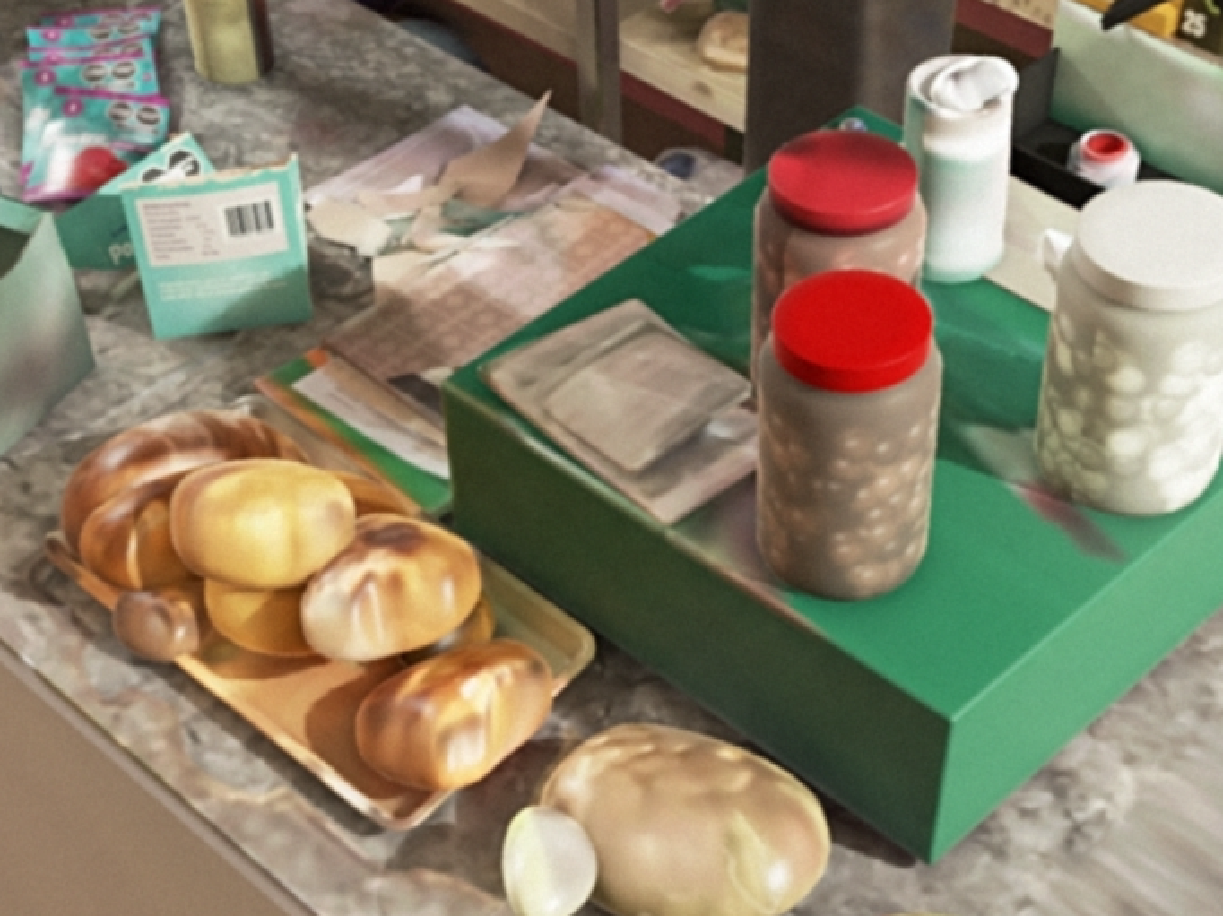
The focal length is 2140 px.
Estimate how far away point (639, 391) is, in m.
1.16
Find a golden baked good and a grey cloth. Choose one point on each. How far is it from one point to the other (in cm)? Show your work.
Golden baked good: at (239, 509), depth: about 115.7 cm
Grey cloth: at (675, 416), depth: about 114.3 cm
Difference in the image plane: about 24.0 cm
Depth difference = 115.7 - 114.3 = 1.4 cm
Distance = sqrt(difference in the image plane^2 + depth difference^2) = sqrt(24.0^2 + 1.4^2) = 24.0 cm
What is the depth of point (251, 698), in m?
1.20
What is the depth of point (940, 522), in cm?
110.3
